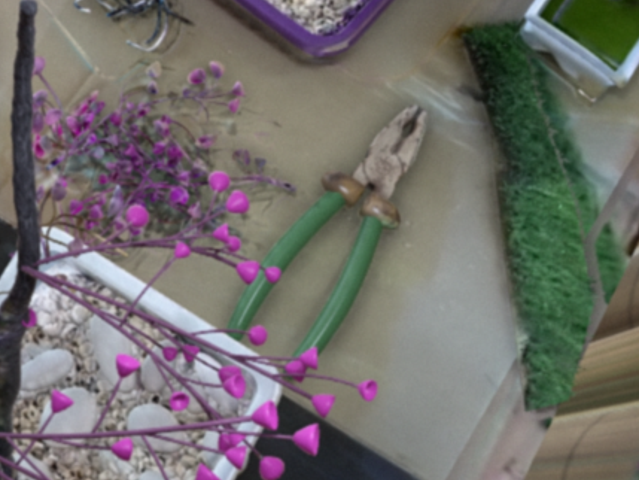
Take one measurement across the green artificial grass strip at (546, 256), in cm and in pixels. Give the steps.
Physical size ~ 23.6 cm
Edges: (507, 22), (569, 394)
Apparent size = sqrt((569 - 507)**2 + (394 - 22)**2) = 377 px
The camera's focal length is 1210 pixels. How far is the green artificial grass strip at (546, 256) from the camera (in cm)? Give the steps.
Distance = focal length * physical size / apparent size = 1210 * 23.6 / 377 = 75.7 cm
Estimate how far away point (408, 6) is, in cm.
77.5
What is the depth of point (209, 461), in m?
0.57
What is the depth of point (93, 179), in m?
0.73
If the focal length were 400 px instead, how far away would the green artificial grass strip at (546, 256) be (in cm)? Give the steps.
Distance = focal length * physical size / apparent size = 400 * 23.6 / 377 = 25.0 cm
